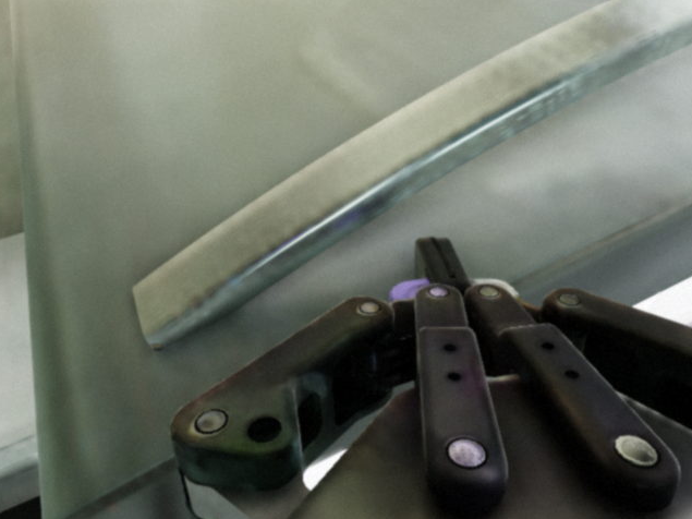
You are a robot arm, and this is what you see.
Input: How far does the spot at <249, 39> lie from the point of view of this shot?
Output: 30 cm
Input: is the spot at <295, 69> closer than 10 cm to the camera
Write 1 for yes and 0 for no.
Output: 0
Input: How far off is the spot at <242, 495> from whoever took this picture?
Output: 8 cm
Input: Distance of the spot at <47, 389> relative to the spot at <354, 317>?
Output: 13 cm
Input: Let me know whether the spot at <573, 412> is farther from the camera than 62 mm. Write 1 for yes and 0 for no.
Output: 1
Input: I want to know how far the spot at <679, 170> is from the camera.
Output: 20 cm
